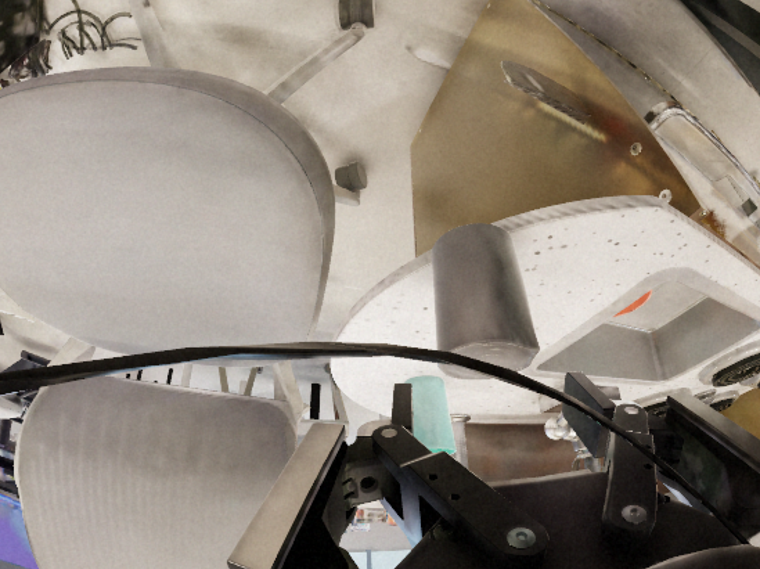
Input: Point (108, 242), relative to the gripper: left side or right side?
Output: left
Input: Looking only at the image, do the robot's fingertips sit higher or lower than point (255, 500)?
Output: higher
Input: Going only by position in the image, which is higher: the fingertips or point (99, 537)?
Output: the fingertips
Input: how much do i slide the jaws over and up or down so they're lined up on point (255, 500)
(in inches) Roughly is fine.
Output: left by 10 inches, down by 11 inches
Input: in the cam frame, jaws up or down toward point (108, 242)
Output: up
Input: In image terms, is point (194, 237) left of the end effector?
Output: yes
